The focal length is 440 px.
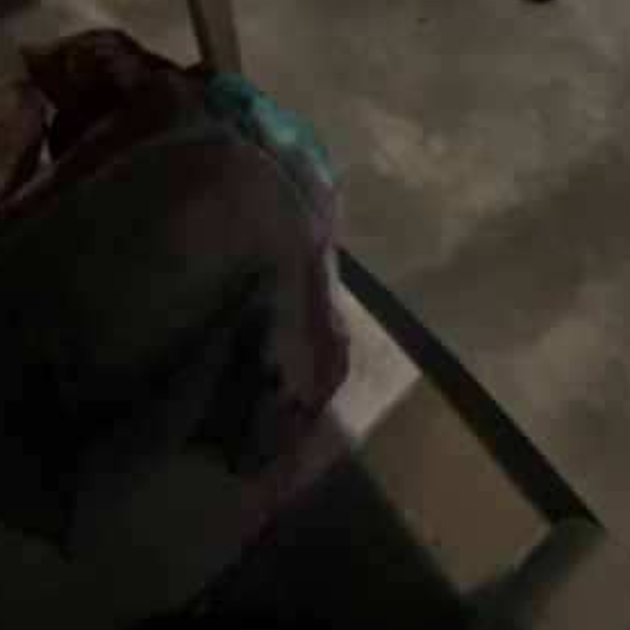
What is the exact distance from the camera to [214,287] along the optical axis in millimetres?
316

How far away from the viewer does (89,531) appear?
1.251 feet

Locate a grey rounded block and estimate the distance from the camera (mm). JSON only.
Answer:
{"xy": [619, 601], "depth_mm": 387}

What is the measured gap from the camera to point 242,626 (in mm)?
341

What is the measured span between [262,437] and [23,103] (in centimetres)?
44.3

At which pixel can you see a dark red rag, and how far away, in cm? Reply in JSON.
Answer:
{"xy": [114, 67], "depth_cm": 39.8}

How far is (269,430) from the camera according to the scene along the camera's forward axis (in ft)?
1.274

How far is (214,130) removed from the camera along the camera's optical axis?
328 mm

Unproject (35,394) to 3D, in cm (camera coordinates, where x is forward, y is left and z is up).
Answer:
(30.2, 17.3, -4.7)

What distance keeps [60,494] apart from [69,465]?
3.9 cm

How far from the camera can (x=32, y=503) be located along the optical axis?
36.7 cm

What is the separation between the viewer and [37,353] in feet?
0.932

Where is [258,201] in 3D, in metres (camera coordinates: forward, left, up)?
(0.320, 0.037, 0.087)

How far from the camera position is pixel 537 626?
1.290 ft

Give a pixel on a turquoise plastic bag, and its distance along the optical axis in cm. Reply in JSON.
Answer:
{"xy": [264, 117], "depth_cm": 42.8}
